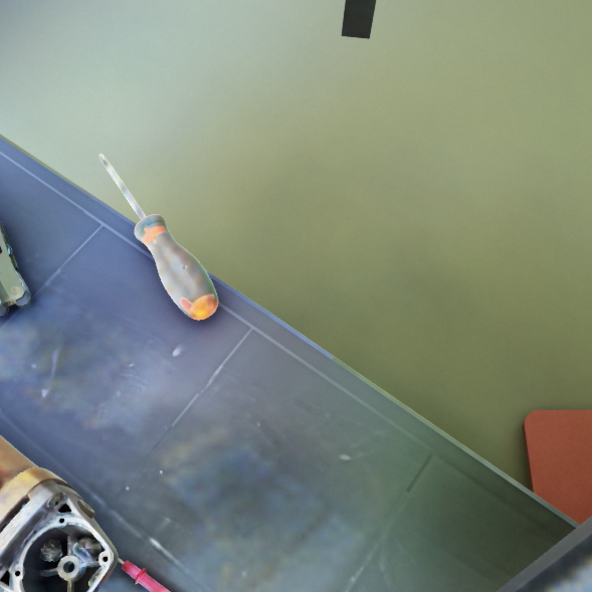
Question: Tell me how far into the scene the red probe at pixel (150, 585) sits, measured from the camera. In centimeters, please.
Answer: 49 centimetres.

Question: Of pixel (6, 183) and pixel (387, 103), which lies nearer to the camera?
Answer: Pixel (6, 183).

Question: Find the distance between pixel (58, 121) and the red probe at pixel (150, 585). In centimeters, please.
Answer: 139 centimetres.

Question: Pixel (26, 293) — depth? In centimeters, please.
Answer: 59 centimetres.

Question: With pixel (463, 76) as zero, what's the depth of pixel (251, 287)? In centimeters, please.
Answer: -21 centimetres.

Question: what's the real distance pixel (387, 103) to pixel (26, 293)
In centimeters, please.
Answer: 121 centimetres.

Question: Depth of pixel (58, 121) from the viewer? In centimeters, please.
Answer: 163 centimetres.

